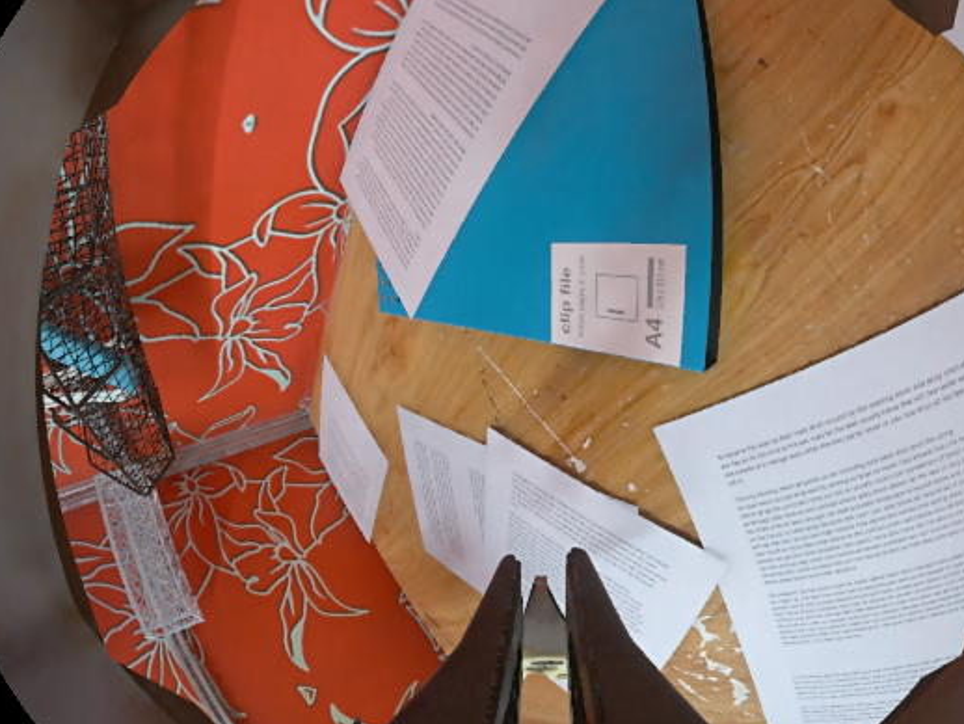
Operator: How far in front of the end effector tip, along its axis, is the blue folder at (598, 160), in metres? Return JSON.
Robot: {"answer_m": 0.162}
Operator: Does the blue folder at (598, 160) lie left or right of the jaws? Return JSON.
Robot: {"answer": "right"}
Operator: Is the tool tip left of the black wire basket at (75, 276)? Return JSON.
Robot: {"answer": false}
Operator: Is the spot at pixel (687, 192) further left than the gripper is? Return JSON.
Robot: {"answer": false}
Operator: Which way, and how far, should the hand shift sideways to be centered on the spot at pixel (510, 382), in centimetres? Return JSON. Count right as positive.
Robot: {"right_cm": -2.1}
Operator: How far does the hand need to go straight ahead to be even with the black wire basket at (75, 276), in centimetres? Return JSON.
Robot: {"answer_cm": 8.9}
